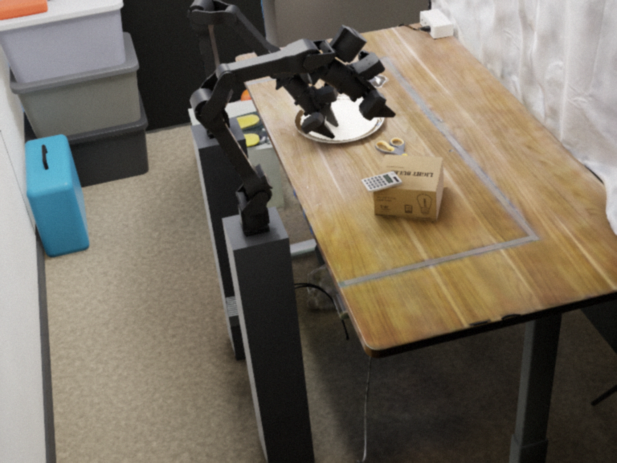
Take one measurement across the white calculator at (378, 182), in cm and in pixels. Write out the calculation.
Actual size: about 8.7 cm
Endpoints: (364, 186), (398, 177)
Apparent size = sqrt((398 - 364)^2 + (186 - 177)^2) = 35 px
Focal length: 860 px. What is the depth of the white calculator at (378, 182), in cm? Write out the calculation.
Depth = focal length * actual size / apparent size = 860 * 8.7 / 35 = 213.8 cm
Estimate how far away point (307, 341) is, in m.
3.040
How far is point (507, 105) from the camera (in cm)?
252.3
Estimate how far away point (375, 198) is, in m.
2.109
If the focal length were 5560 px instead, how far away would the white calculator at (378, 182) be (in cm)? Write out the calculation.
Depth = focal length * actual size / apparent size = 5560 * 8.7 / 35 = 1382.1 cm
